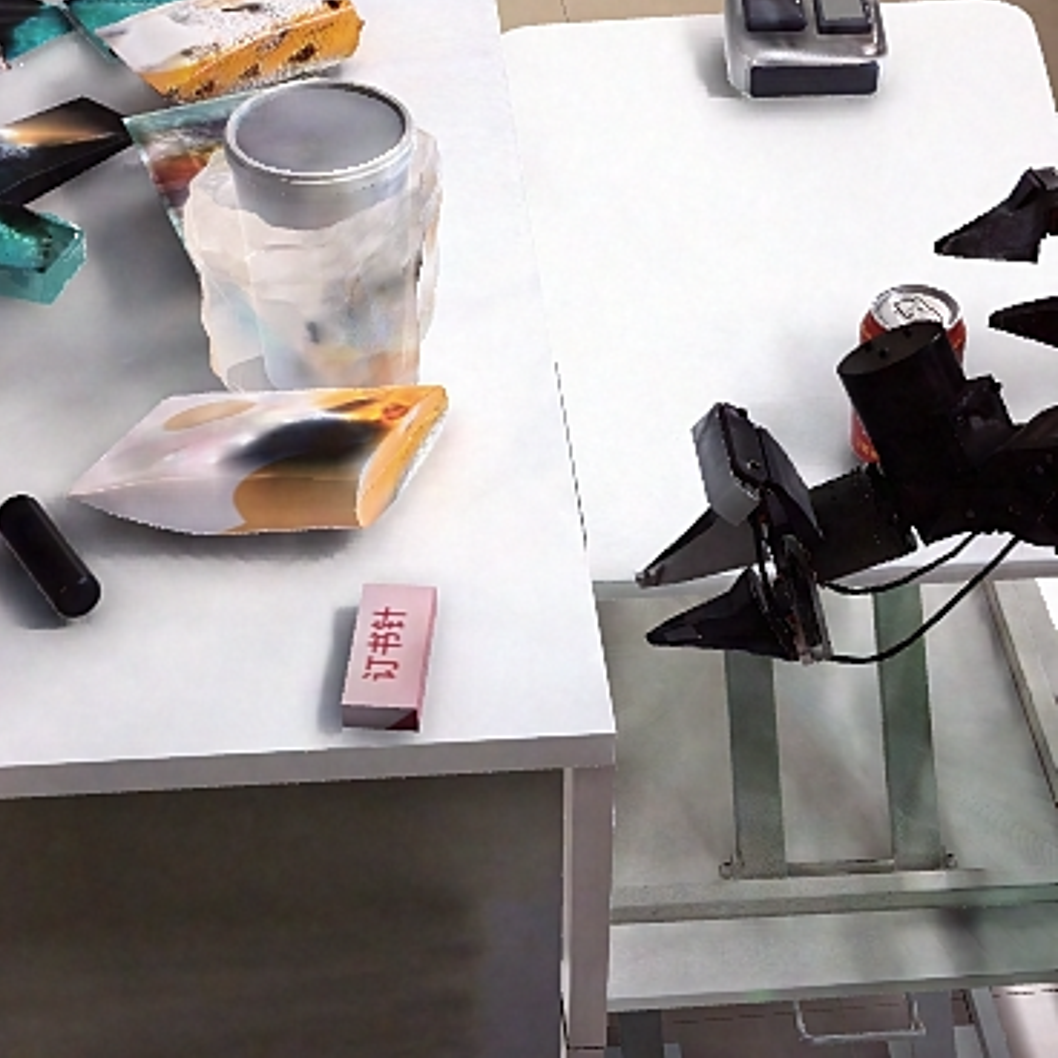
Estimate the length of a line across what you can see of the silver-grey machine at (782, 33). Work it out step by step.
True size ≈ 13.1 cm
Opposite edges: (722, 33), (884, 33)
Size in pixels = 884 - 722 = 162 px
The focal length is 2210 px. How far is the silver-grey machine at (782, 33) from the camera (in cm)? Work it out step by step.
Distance from the camera = focal length × true size / size in pixels = 2210 × 13.1 / 162 = 178.7 cm
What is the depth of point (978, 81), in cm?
182.2
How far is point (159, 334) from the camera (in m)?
1.081
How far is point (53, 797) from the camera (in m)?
0.888
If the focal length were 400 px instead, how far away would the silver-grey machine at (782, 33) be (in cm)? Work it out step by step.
Distance from the camera = focal length × true size / size in pixels = 400 × 13.1 / 162 = 32.3 cm
